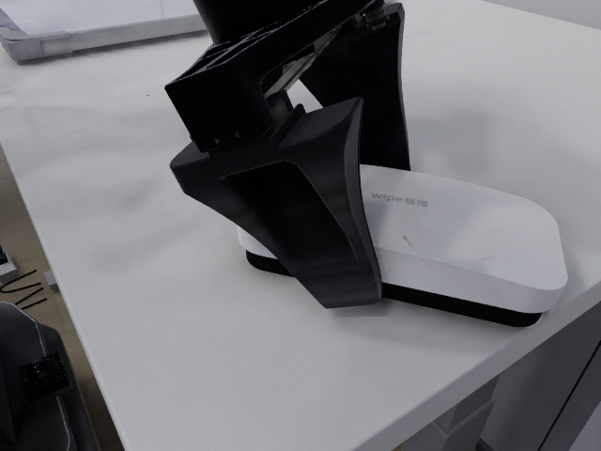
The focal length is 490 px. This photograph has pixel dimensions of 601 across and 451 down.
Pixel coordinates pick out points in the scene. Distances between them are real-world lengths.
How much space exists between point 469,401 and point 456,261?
0.387 m

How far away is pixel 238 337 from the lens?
0.181m

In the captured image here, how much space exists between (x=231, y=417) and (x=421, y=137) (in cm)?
22.4

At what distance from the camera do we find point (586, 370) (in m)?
0.704

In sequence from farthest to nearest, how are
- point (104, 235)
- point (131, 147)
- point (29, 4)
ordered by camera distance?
point (29, 4), point (131, 147), point (104, 235)

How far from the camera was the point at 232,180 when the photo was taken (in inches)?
5.55

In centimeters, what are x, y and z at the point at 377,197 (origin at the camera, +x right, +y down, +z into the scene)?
(3.2, -1.1, 20.1)

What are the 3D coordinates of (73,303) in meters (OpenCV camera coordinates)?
(-0.089, 0.031, 0.193)

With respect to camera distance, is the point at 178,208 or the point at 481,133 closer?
the point at 178,208

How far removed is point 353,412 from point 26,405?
0.808 metres

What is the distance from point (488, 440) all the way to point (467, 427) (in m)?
0.474

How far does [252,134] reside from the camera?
119 mm

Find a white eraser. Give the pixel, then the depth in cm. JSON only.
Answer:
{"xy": [513, 253], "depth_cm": 18.1}

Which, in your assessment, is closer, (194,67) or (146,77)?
(194,67)

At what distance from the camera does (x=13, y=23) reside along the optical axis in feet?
1.513

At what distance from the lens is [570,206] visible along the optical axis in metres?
0.257

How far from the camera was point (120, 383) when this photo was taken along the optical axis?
16.4cm

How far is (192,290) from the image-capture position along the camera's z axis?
20.1 cm
